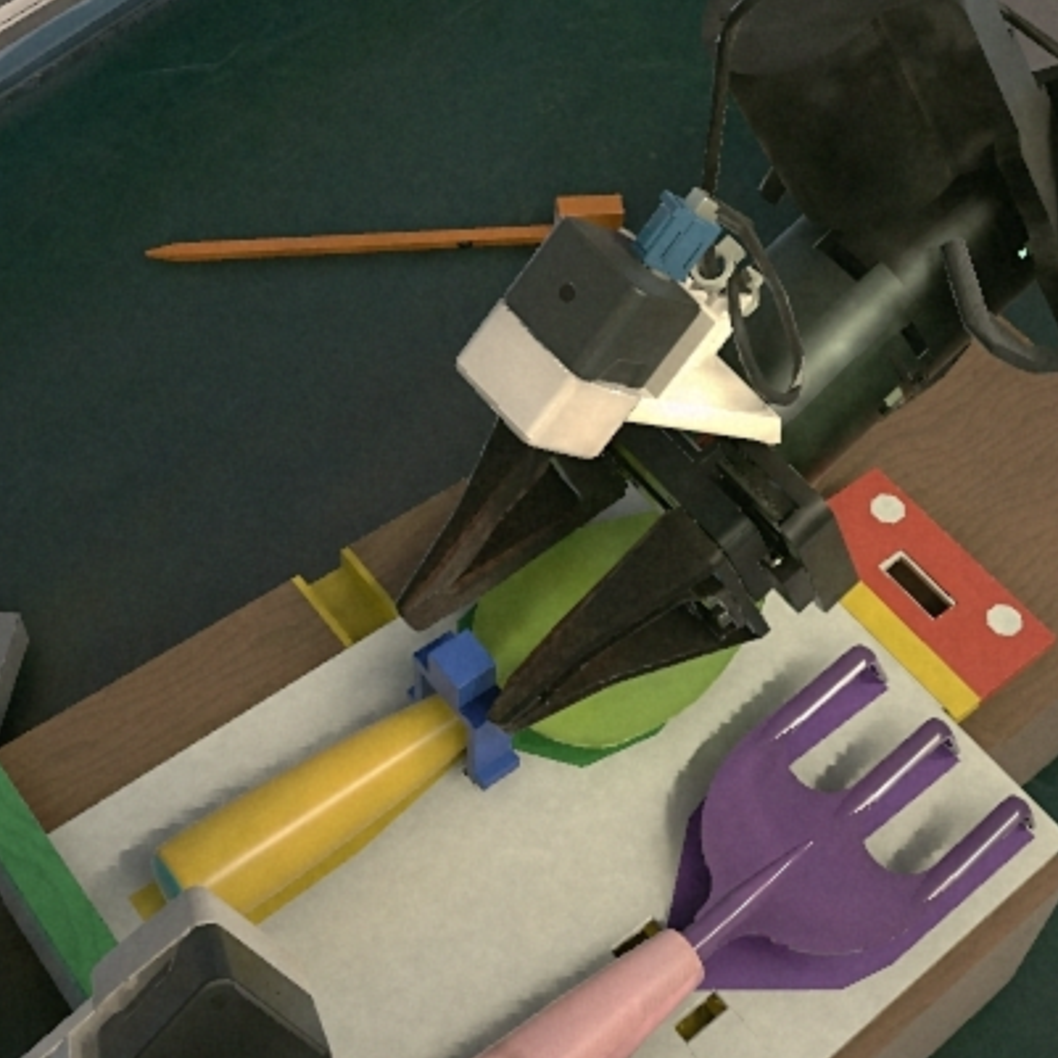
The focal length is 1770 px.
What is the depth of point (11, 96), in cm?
81.7
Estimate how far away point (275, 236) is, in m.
0.749
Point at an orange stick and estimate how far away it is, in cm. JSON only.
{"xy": [589, 209], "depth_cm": 75.6}
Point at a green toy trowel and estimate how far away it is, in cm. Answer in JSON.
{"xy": [283, 850], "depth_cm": 46.2}
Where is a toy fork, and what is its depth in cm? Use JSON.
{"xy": [806, 858], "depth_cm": 48.2}
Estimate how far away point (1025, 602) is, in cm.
59.2
